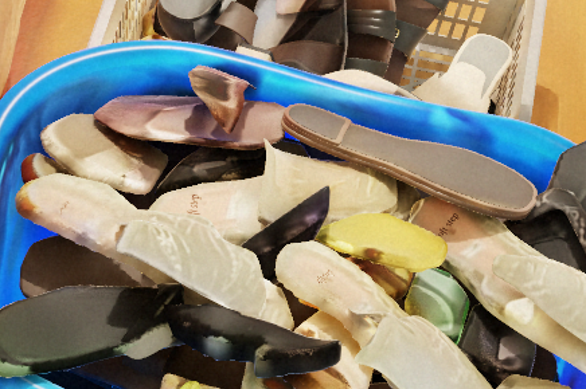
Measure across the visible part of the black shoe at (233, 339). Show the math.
Physical size ≈ 14.4 cm
Endpoints: (166, 320), (327, 367)
Size in pixels = √((327 - 166)² + (367 - 320)²) = 168 px
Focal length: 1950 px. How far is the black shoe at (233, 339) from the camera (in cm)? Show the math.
Distance from the camera = focal length · physical size / size in pixels = 1950 · 14.4 / 168 = 167.1 cm
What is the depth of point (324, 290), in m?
1.650
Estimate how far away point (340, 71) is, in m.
1.897
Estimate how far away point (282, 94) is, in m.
1.828
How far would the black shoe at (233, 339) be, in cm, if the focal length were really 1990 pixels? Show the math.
Distance from the camera = focal length · physical size / size in pixels = 1990 · 14.4 / 168 = 170.6 cm
